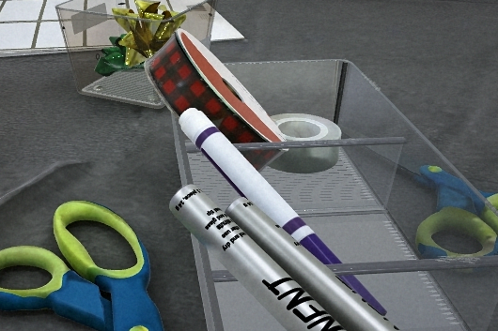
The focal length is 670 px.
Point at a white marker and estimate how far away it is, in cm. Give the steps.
Pixel: (194, 123)
Endpoints: (233, 187), (254, 167)
Span in pixels = √((254 - 233)² + (187 - 167)²) = 29 px
Real span ≈ 1.4 cm
Distance from the camera = focal length · real span / span in pixels = 670 · 1.4 / 29 = 32.3 cm
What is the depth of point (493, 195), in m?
0.379
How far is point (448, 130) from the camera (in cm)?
48.5
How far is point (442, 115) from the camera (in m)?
0.511
